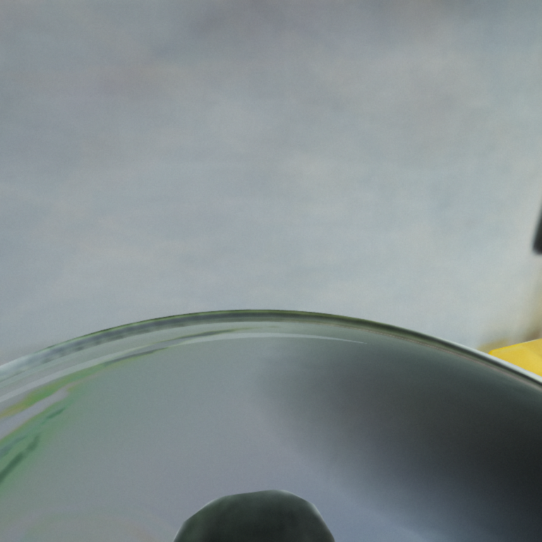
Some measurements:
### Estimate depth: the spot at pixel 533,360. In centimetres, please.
45.3 cm

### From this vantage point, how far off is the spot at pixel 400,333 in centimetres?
24.9 cm

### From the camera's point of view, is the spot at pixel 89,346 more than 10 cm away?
yes

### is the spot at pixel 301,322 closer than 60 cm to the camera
yes

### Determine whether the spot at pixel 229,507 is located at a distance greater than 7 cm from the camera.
yes

